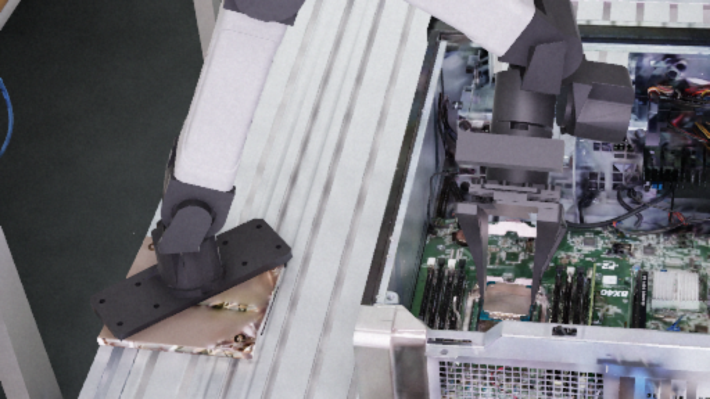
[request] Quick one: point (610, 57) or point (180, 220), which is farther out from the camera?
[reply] point (610, 57)
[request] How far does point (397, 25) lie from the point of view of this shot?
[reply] 1.86m
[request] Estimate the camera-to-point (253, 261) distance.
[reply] 1.52m
